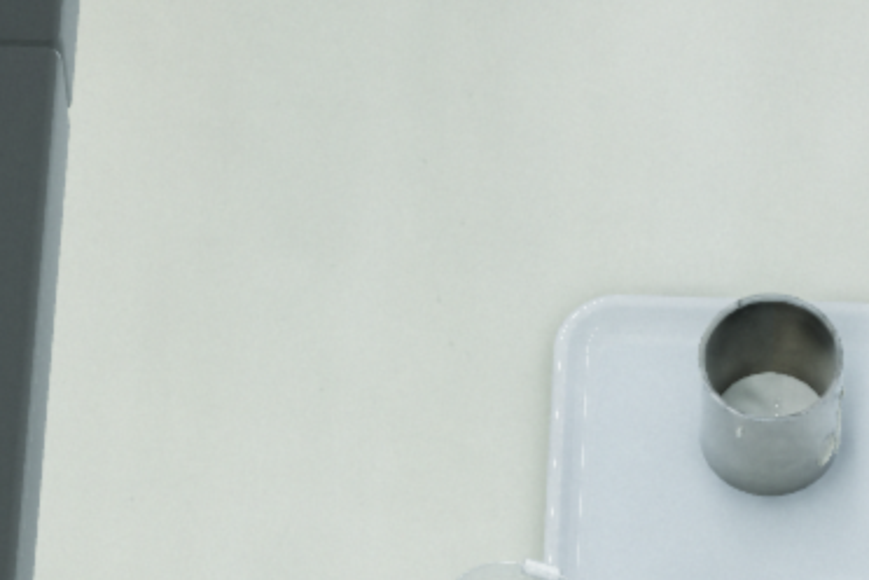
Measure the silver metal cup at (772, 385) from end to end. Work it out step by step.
Physical size: about 10.3 cm
Edge pixels: (772, 292), (772, 495)
Apparent size = 495 - 292 = 203 px
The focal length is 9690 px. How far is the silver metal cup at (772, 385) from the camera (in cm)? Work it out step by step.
Distance = focal length * physical size / apparent size = 9690 * 10.3 / 203 = 491.7 cm
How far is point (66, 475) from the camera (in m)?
4.756
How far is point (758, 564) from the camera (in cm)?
472.0
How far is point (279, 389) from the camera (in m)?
4.775
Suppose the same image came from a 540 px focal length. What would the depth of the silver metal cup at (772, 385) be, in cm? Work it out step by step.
Distance = focal length * physical size / apparent size = 540 * 10.3 / 203 = 27.4 cm
